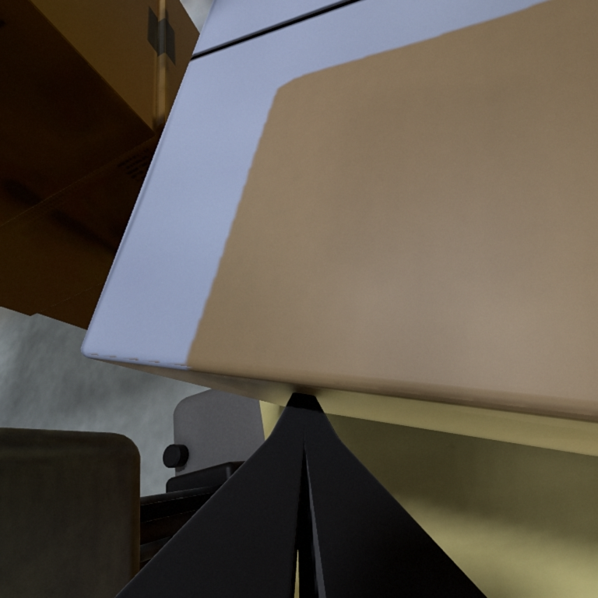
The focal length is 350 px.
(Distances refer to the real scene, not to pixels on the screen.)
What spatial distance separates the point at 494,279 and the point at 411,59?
0.071m

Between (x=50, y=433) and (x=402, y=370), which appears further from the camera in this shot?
(x=50, y=433)

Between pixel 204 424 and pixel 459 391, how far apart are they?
26.28 inches

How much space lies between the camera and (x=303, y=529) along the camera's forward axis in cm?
8.5

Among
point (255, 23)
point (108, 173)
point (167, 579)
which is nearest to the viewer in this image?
point (167, 579)

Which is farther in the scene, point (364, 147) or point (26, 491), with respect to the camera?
point (26, 491)

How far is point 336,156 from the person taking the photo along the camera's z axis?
9.5 centimetres

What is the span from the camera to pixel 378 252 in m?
0.079

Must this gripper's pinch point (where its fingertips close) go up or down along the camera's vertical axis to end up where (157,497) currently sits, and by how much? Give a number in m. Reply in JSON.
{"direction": "down", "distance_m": 0.193}

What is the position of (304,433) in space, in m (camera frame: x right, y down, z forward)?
(0.001, 0.029, 0.076)

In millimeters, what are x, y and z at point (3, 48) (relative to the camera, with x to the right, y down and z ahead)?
(-346, -293, 404)

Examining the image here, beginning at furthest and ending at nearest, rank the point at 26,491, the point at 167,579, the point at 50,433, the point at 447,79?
the point at 50,433
the point at 26,491
the point at 447,79
the point at 167,579

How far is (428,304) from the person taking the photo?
70 millimetres

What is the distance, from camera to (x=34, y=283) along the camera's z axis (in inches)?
32.08

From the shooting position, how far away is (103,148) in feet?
1.746

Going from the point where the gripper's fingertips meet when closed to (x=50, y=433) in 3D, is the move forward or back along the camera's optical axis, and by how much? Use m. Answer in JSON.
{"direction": "forward", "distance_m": 0.084}

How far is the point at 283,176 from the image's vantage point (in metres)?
0.100

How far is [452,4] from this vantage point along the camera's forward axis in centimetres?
9.9

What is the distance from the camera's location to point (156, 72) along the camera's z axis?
609 millimetres

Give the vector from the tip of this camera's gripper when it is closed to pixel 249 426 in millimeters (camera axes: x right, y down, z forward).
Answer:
(-90, 195, 509)

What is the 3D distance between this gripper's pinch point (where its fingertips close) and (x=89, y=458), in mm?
165

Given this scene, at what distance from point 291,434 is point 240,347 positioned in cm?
2.3

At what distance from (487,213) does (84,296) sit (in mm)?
1043

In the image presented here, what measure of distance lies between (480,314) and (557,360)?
1.4cm

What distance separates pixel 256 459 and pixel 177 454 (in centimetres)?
64.4

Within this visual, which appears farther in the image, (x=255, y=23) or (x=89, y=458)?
(x=89, y=458)

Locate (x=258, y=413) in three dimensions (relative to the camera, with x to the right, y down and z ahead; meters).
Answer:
(-0.074, 0.206, 0.623)
